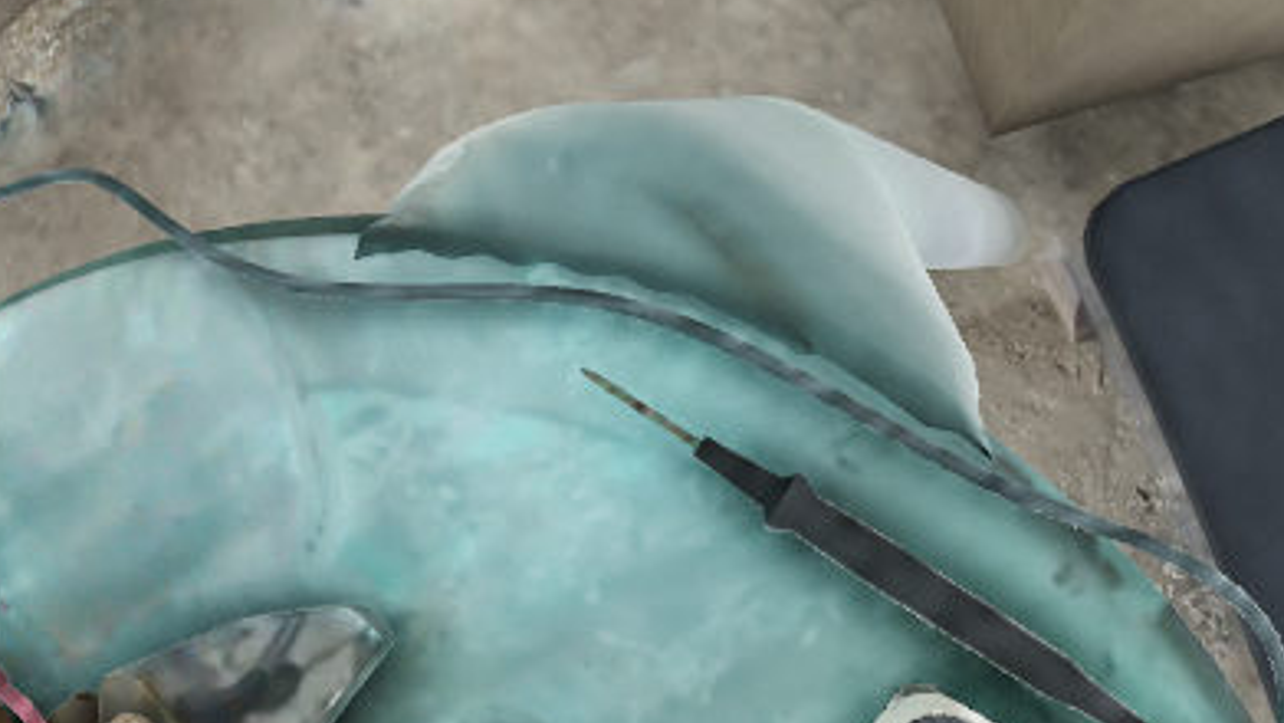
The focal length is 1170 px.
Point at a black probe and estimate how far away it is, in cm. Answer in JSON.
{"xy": [845, 540], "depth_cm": 18.3}
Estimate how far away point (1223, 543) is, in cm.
54.0
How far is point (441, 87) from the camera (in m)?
0.63
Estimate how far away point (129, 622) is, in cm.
19.4
